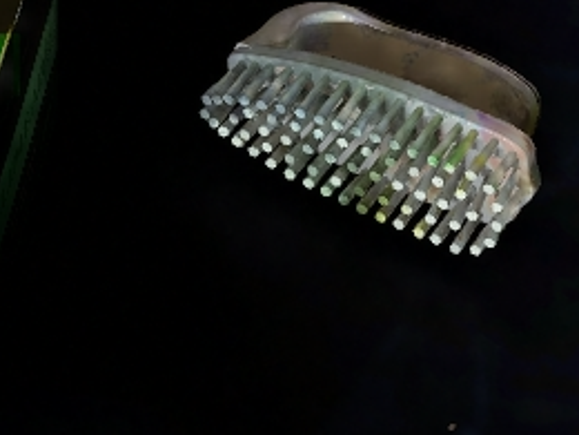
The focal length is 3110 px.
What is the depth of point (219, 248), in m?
0.959
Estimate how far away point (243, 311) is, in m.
0.946
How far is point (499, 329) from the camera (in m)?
0.955
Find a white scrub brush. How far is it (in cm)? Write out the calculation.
Position in the image: (381, 99)
Opposite edges: (234, 49), (538, 185)
Size in the image = sqrt((538 - 234)^2 + (185 - 49)^2) = 333 px
Actual size: about 10.5 cm
Depth = focal length * actual size / size in the image = 3110 * 10.5 / 333 = 98.1 cm
